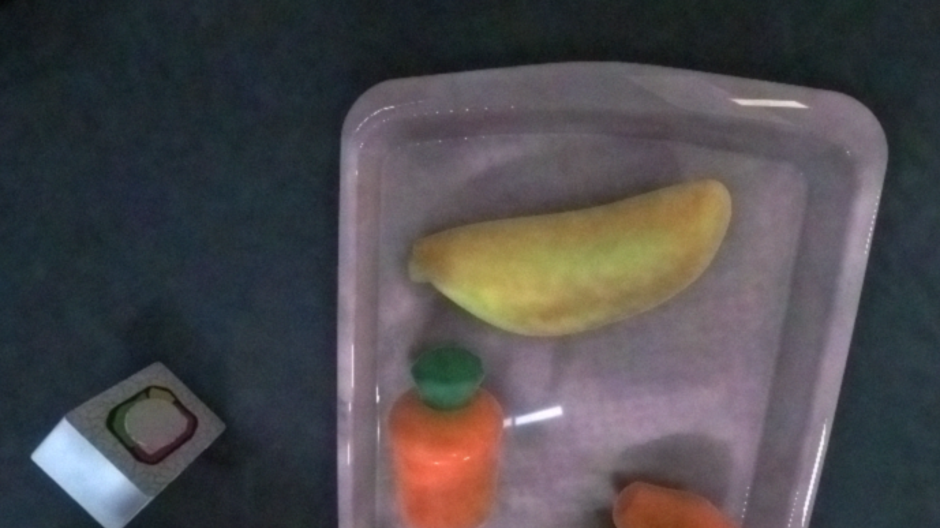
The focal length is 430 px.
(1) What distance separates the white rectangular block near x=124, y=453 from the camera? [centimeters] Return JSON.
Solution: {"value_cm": 13.5}
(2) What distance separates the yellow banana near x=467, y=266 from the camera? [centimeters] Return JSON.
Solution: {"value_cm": 11.3}
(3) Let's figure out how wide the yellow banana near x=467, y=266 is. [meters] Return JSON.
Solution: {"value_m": 0.031}
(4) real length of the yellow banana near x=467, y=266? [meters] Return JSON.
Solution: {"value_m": 0.072}
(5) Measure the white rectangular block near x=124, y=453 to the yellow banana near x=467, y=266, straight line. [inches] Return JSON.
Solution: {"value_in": 4.9}
